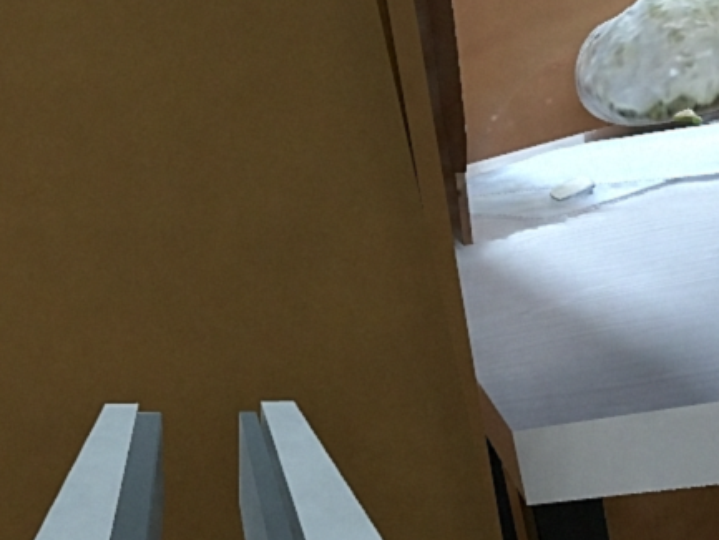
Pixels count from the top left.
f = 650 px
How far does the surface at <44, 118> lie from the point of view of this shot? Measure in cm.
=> Approximately 11.6 centimeters
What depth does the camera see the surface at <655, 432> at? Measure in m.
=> Approximately 0.149 meters
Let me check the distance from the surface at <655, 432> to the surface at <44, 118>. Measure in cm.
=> Approximately 13.6 centimeters
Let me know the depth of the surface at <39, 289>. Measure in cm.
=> Approximately 12.3 centimeters
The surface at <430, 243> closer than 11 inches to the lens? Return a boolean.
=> True
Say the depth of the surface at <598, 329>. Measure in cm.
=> Approximately 19.4 centimeters
